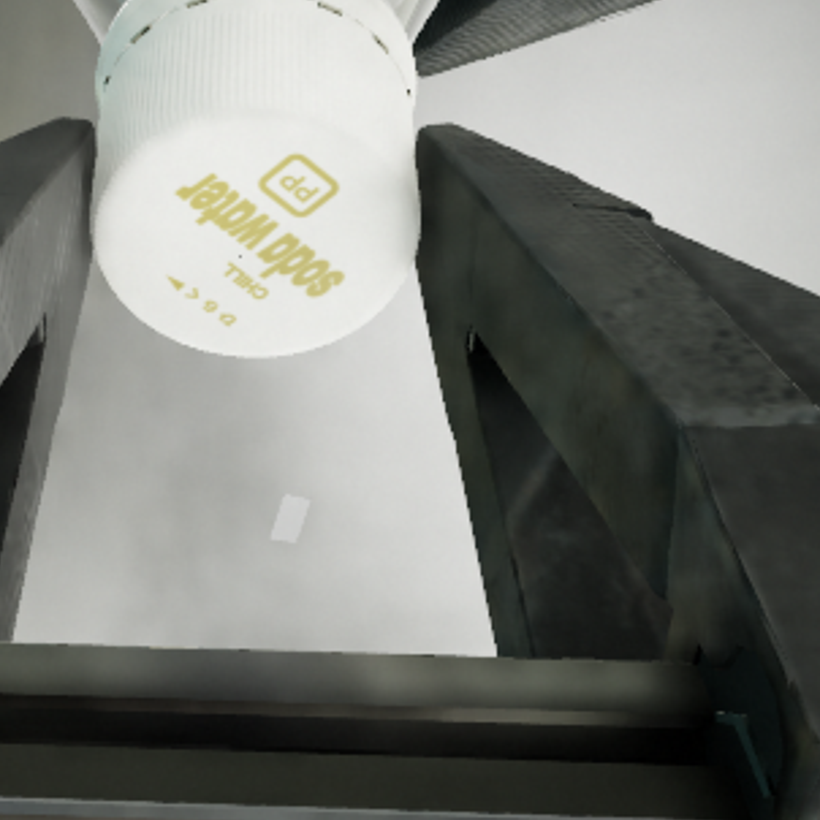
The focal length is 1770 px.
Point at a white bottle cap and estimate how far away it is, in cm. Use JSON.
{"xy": [267, 207], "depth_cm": 15.5}
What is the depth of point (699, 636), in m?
0.09
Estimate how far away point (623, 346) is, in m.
0.10
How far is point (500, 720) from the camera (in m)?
0.09
